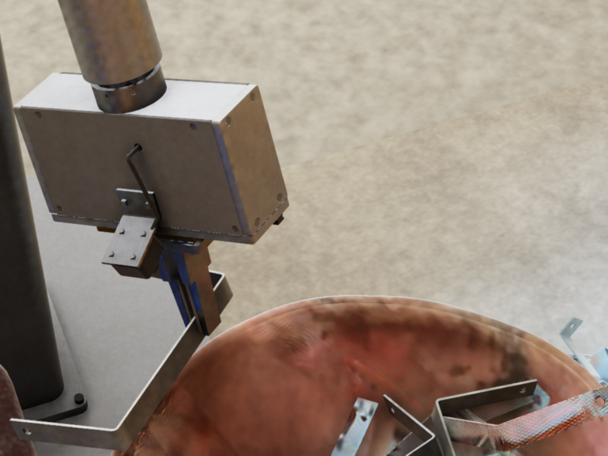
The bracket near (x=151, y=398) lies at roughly 109 cm from the camera.
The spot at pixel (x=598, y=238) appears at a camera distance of 202 cm.
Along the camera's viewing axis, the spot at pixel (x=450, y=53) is 222 cm out.
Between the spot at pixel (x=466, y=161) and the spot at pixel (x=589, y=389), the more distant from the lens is the spot at pixel (x=466, y=161).
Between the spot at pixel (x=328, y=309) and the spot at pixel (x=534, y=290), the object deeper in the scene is the spot at pixel (x=534, y=290).
